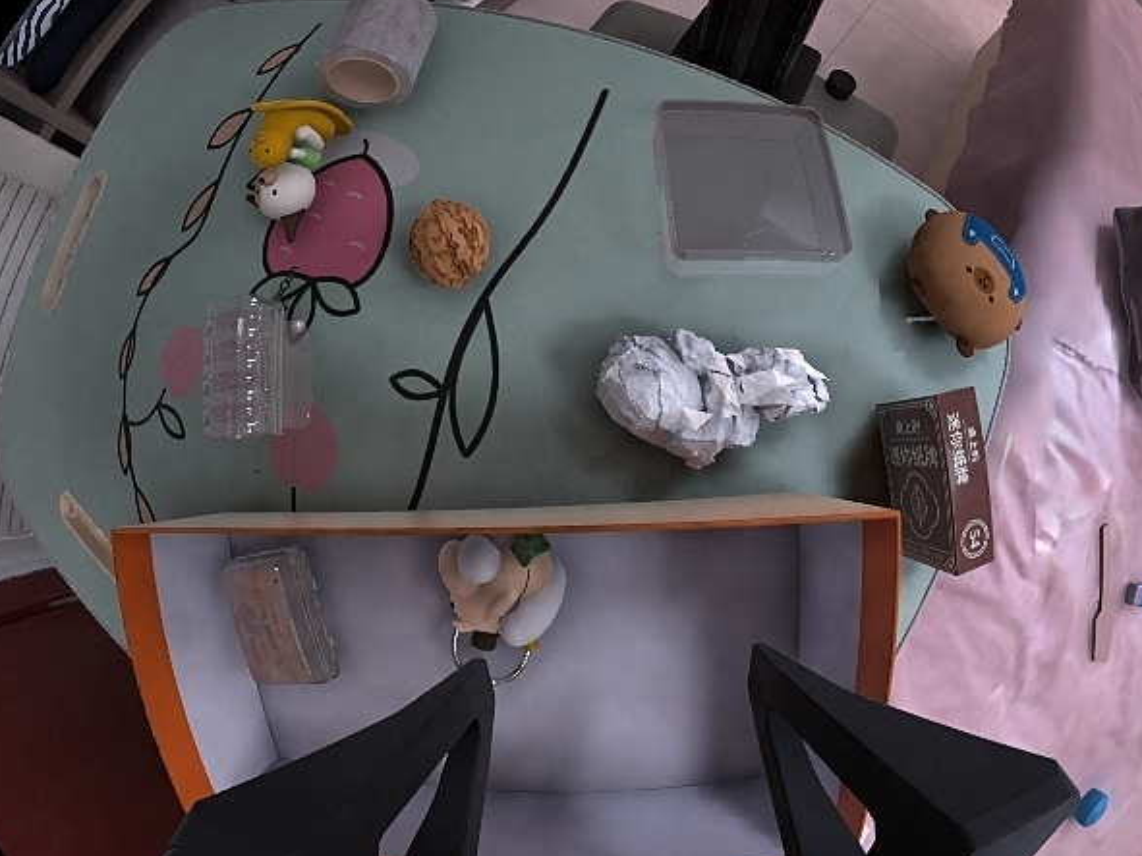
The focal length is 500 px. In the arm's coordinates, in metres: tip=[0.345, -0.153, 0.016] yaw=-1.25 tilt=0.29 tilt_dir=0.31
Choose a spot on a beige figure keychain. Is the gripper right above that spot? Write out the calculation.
Beige figure keychain: at (518, 596)
Spot straight below the gripper: (616, 593)
Gap right in the image ~ -0.030 m
Gap up in the image ~ 0.009 m
Image right, in the arm's axes = (cos(yaw), sin(yaw)) = (cos(-1.25), sin(-1.25)) = (0.315, -0.949)
Image up, in the arm's axes = (-sin(yaw), cos(yaw)) = (0.949, 0.315)
Move = gap right * image right + gap up * image up = -0.030 * (0.315, -0.949) + 0.009 * (0.949, 0.315) = (-0.001, 0.031) m
Target = tip + move = (0.345, -0.153) + (-0.001, 0.031) = (0.344, -0.122) m
Length of the move = sqrt((-0.001)**2 + 0.031**2) = 0.031 m
Lined up (within 0.02 m)? 0.031 >= 0.02, so no
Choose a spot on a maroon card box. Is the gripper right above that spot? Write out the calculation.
Maroon card box: at (930, 462)
Spot straight below the gripper: (616, 593)
Gap right in the image ~ 0.109 m
Gap up in the image ~ 0.042 m
Image right, in the arm's axes = (cos(yaw), sin(yaw)) = (cos(-1.25), sin(-1.25)) = (0.315, -0.949)
Image up, in the arm's axes = (-sin(yaw), cos(yaw)) = (0.949, 0.315)
Move = gap right * image right + gap up * image up = 0.109 * (0.315, -0.949) + 0.042 * (0.949, 0.315) = (0.074, -0.090) m
Target = tip + move = (0.345, -0.153) + (0.074, -0.090) = (0.419, -0.243) m
Length of the move = sqrt(0.074**2 + (-0.090)**2) = 0.117 m
Lined up (within 0.02 m)? 0.117 >= 0.02, so no
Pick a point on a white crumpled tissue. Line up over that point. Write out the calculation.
White crumpled tissue: at (673, 389)
Spot straight below the gripper: (616, 593)
Gap right in the image ~ 0.021 m
Gap up in the image ~ 0.069 m
Image right, in the arm's axes = (cos(yaw), sin(yaw)) = (cos(-1.25), sin(-1.25)) = (0.315, -0.949)
Image up, in the arm's axes = (-sin(yaw), cos(yaw)) = (0.949, 0.315)
Move = gap right * image right + gap up * image up = 0.021 * (0.315, -0.949) + 0.069 * (0.949, 0.315) = (0.072, 0.002) m
Target = tip + move = (0.345, -0.153) + (0.072, 0.002) = (0.417, -0.151) m
Length of the move = sqrt(0.072**2 + 0.002**2) = 0.072 m
Lined up already (within 0.02 m)? 0.072 >= 0.02, so no
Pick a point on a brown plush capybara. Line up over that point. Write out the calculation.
Brown plush capybara: at (953, 275)
Spot straight below the gripper: (616, 593)
Gap right in the image ~ 0.132 m
Gap up in the image ~ 0.110 m
Image right, in the arm's axes = (cos(yaw), sin(yaw)) = (cos(-1.25), sin(-1.25)) = (0.315, -0.949)
Image up, in the arm's axes = (-sin(yaw), cos(yaw)) = (0.949, 0.315)
Move = gap right * image right + gap up * image up = 0.132 * (0.315, -0.949) + 0.110 * (0.949, 0.315) = (0.146, -0.091) m
Target = tip + move = (0.345, -0.153) + (0.146, -0.091) = (0.491, -0.244) m
Length of the move = sqrt(0.146**2 + (-0.091)**2) = 0.172 m
Lined up already (within 0.02 m)? 0.172 >= 0.02, so no
